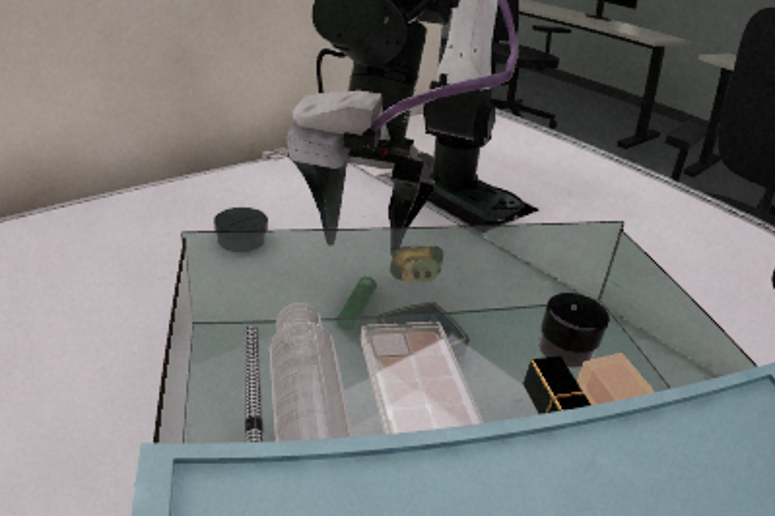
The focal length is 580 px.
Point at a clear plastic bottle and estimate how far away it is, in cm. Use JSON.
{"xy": [311, 392], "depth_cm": 28.5}
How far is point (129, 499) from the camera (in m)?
0.34
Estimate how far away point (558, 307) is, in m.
0.37
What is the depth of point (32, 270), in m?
0.58
